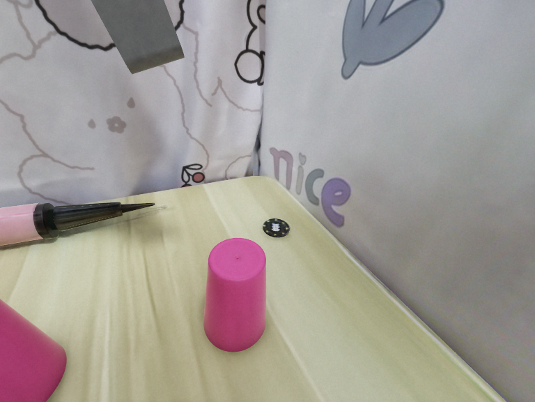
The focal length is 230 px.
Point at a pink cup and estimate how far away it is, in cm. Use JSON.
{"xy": [240, 264], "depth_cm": 17.2}
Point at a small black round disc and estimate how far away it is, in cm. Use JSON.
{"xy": [269, 226], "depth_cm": 33.5}
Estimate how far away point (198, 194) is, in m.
0.391
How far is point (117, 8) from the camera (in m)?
0.122
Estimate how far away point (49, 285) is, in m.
0.234
